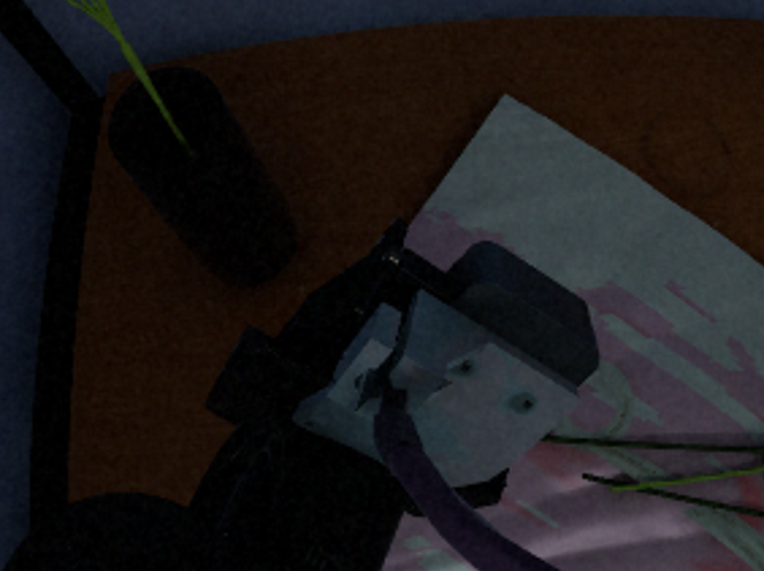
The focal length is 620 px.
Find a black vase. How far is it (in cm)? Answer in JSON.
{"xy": [209, 220], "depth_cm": 41.5}
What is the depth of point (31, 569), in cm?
10.2
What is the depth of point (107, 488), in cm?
50.6
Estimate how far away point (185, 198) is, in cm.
38.5
